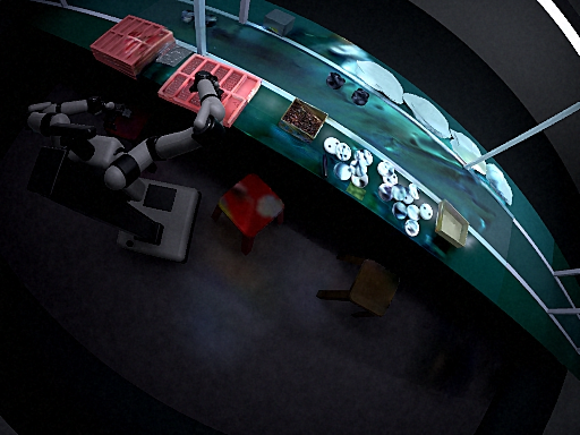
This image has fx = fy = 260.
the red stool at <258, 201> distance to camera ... 5 ft
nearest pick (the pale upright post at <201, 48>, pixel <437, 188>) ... the pale upright post at <201, 48>
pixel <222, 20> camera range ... 4 ft
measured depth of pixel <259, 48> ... 4 ft
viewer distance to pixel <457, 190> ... 4 ft
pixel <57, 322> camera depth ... 4 ft
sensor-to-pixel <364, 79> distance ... 4 ft
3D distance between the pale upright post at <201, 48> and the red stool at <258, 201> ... 3 ft
